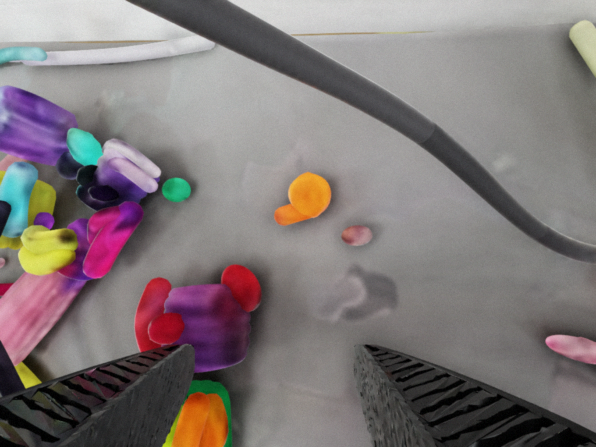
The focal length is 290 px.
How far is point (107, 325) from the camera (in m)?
0.128
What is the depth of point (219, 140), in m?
0.137
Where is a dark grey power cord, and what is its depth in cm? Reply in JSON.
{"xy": [229, 30], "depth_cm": 2.6}
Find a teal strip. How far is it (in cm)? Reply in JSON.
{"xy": [4, 57], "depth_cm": 16.8}
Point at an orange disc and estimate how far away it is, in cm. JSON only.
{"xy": [310, 200], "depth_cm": 10.2}
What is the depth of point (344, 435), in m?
0.100
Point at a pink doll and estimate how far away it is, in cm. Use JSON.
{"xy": [51, 280], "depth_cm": 11.8}
